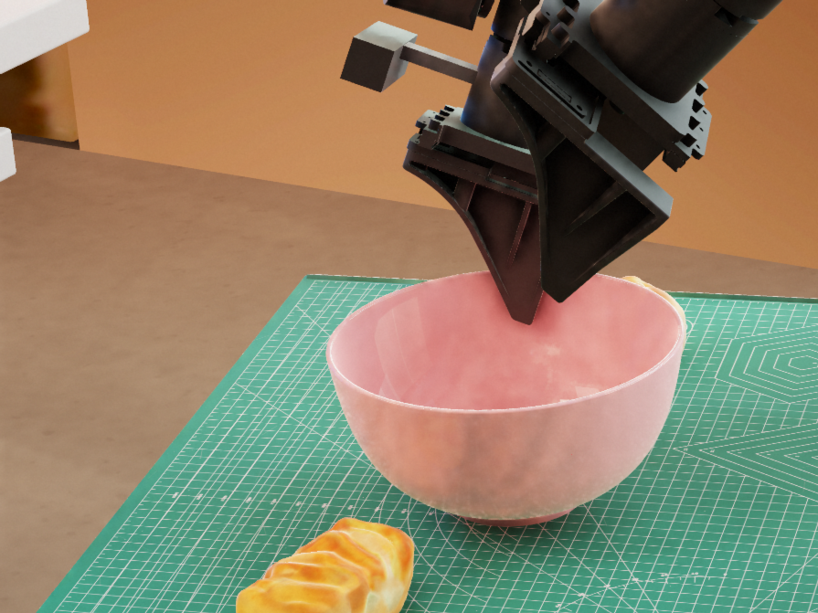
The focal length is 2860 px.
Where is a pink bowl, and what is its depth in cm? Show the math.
Position in the image: (554, 390)
Endpoints: (337, 394), (671, 402)
Apparent span = sqrt((671 - 337)^2 + (402 - 394)^2) = 334 px
Actual span ≈ 18.3 cm
Depth = focal length * actual span / apparent span = 2860 * 18.3 / 334 = 156.7 cm
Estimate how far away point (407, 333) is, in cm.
167.9
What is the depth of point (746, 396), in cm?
174.3
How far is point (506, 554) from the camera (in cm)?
157.7
